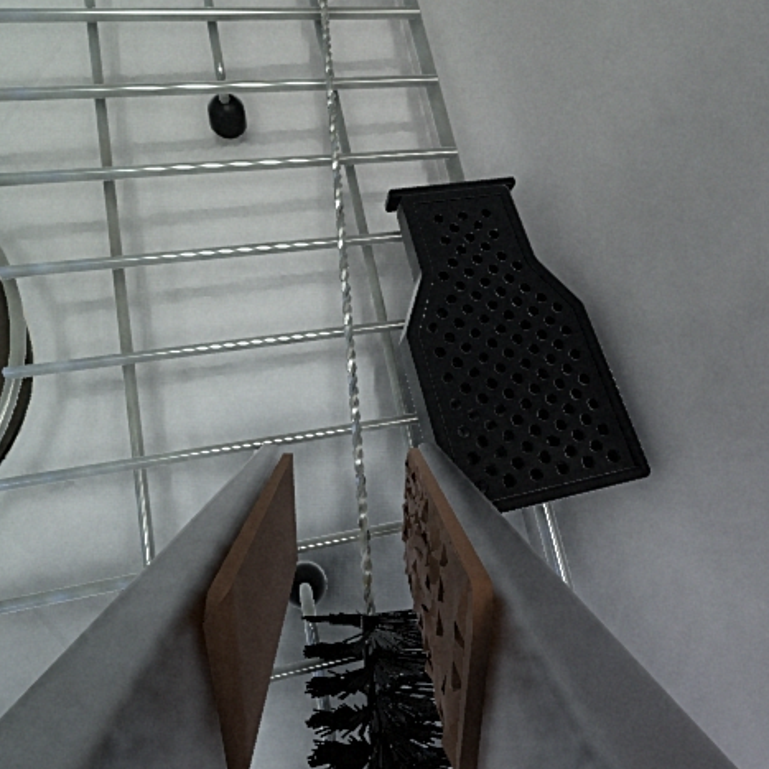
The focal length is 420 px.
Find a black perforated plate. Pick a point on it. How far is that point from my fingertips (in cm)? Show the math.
Where the fingertips would meet: pixel (349, 506), depth ≈ 8.9 cm
Black perforated plate: pixel (506, 371), depth ≈ 10.9 cm
Forward = object depth - fingertip depth = 10.9 - 8.9 = 2.0 cm
Right of the fingertips ≈ 4.1 cm
Down from the fingertips ≈ -3.2 cm
Total distance = sqrt(forward^2 + right^2 + down^2) = sqrt(2.0^2 + 4.1^2 + (-3.2)^2) = 5.6 cm
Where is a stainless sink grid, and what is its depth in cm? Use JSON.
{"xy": [231, 127], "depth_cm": 14.2}
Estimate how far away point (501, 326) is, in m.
0.114
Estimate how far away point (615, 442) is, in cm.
10.8
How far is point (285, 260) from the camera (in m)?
0.143
